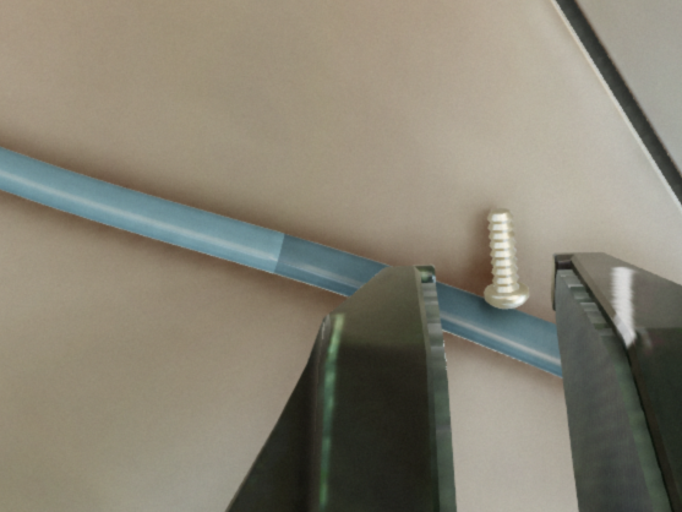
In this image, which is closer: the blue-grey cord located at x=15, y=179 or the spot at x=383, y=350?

spot at x=383, y=350

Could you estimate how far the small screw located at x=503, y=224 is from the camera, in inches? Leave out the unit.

4.5

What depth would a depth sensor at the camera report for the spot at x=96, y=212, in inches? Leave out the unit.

4.5

